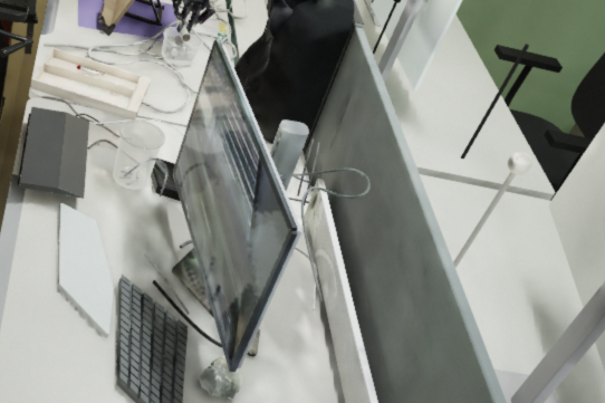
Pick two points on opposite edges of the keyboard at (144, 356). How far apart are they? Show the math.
True size ≈ 13.3 cm
Edge pixels: (117, 356), (185, 358)
Apparent size = √((185 - 117)² + (358 - 356)²) = 68 px
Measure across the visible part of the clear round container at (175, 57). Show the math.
True size ≈ 10.5 cm
Edge pixels: (162, 42), (197, 50)
Apparent size = √((197 - 162)² + (50 - 42)²) = 36 px
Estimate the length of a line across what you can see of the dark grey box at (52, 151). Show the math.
True size ≈ 14.7 cm
Edge pixels: (25, 147), (86, 157)
Apparent size = √((86 - 25)² + (157 - 147)²) = 62 px
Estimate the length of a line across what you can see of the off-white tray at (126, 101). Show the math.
True size ≈ 29.3 cm
Edge pixels: (39, 67), (142, 99)
Apparent size = √((142 - 39)² + (99 - 67)²) = 108 px
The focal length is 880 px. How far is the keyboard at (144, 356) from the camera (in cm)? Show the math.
Distance from the camera = focal length × true size / apparent size = 880 × 13.3 / 68 = 172.1 cm
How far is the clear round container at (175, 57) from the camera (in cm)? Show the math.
Distance from the camera = focal length × true size / apparent size = 880 × 10.5 / 36 = 256.7 cm
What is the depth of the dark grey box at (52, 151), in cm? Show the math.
Distance from the camera = focal length × true size / apparent size = 880 × 14.7 / 62 = 208.6 cm
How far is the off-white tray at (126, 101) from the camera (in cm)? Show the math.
Distance from the camera = focal length × true size / apparent size = 880 × 29.3 / 108 = 238.7 cm
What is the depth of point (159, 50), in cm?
266.2
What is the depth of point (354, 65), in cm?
215.5
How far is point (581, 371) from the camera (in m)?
2.037
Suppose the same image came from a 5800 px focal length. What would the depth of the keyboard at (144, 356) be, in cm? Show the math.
Distance from the camera = focal length × true size / apparent size = 5800 × 13.3 / 68 = 1134.4 cm
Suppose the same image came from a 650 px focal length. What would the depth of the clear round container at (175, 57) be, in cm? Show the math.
Distance from the camera = focal length × true size / apparent size = 650 × 10.5 / 36 = 189.6 cm
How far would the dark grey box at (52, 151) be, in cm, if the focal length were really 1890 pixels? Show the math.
Distance from the camera = focal length × true size / apparent size = 1890 × 14.7 / 62 = 448.1 cm
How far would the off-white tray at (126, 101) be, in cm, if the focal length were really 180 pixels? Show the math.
Distance from the camera = focal length × true size / apparent size = 180 × 29.3 / 108 = 48.8 cm
